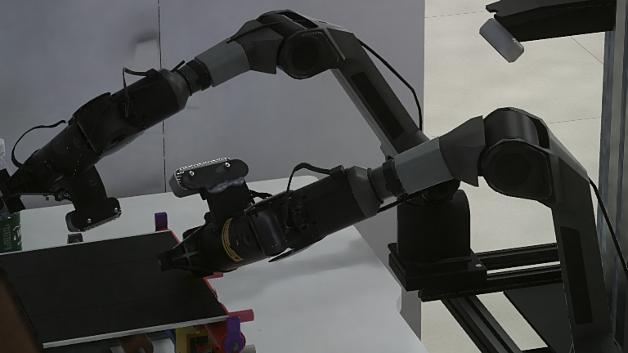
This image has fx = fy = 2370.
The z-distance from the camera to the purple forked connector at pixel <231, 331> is 2.54 metres.
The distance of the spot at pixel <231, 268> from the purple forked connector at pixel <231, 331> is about 0.07 metres.
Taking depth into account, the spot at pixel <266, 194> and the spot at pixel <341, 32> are 0.44 metres apart.
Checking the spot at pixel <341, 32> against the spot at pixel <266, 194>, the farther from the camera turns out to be the spot at pixel <341, 32>.
